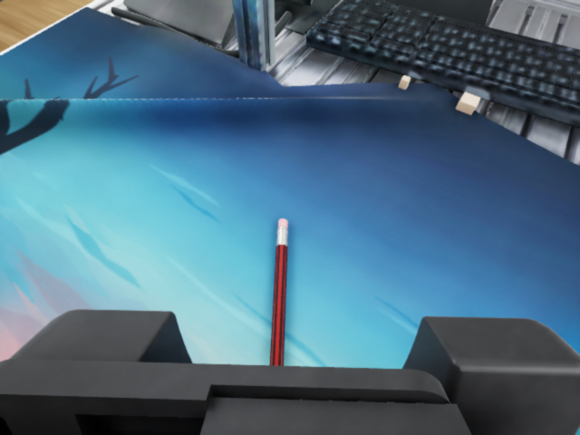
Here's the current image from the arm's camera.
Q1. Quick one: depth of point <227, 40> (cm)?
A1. 35.3

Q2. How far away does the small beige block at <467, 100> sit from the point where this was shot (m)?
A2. 0.293

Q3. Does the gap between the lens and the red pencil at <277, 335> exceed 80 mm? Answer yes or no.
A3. Yes.

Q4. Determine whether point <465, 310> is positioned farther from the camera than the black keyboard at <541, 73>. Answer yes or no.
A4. No.

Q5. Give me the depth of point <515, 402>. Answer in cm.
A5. 4.2

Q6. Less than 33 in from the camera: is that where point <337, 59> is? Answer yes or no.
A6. Yes.

